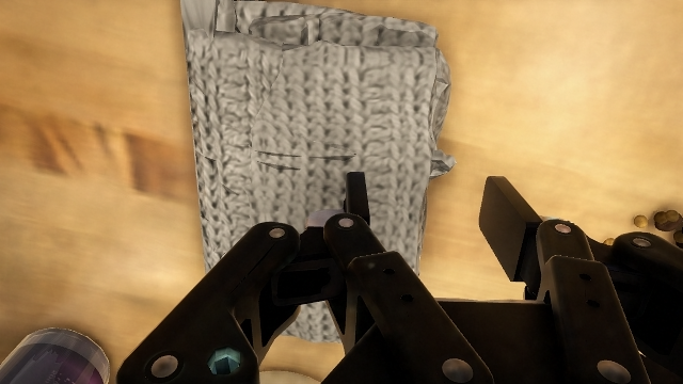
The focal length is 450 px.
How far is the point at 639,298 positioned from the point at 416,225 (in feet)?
0.279

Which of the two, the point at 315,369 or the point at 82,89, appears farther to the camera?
the point at 315,369

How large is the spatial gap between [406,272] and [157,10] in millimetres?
136

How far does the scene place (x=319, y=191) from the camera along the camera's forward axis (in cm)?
18.0

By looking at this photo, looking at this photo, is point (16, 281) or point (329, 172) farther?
point (16, 281)

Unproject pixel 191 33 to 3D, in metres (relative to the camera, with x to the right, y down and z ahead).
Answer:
(-0.054, -0.057, 0.161)

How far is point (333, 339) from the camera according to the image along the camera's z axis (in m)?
0.211

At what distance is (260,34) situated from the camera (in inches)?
6.40

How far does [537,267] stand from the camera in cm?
12.7

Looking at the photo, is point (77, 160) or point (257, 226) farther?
point (77, 160)

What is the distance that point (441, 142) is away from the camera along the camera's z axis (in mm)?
185

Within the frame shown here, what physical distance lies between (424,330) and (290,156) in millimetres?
109

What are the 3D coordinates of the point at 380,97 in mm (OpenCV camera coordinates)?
(15, -35, 168)

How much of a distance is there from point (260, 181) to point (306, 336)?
0.259ft

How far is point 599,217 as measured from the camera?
19.8 centimetres

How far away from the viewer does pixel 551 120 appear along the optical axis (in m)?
0.182

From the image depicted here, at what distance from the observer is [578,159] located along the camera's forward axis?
0.617 feet
